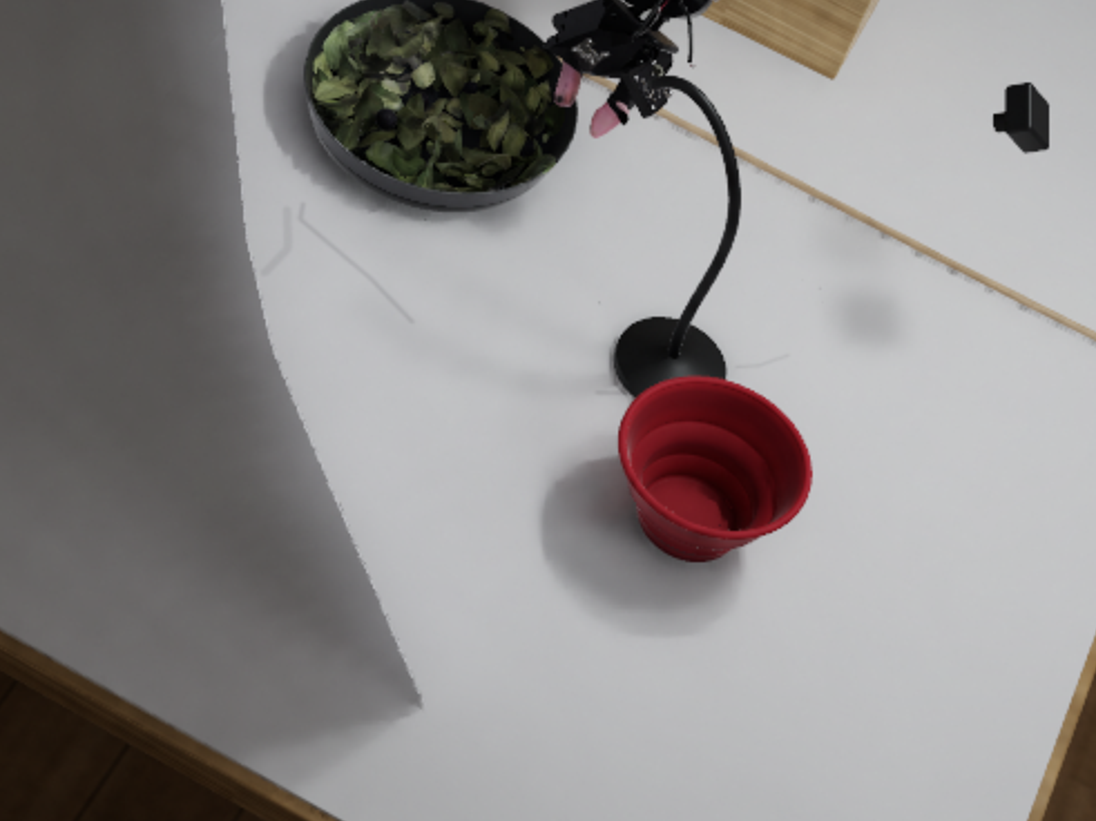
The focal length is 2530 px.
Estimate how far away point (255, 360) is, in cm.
179.2
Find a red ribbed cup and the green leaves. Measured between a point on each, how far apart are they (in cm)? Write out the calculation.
Red ribbed cup: pixel (731, 447), depth ≈ 177.4 cm
Green leaves: pixel (367, 43), depth ≈ 201.5 cm
Offset across the image ≈ 39.7 cm
Depth offset = 201.5 - 177.4 = 24.1 cm
Distance = √(offset across the image² + depth offset²) = √(39.7² + 24.1²) = 46.4 cm
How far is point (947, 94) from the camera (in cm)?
212.0
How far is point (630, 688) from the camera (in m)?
1.675
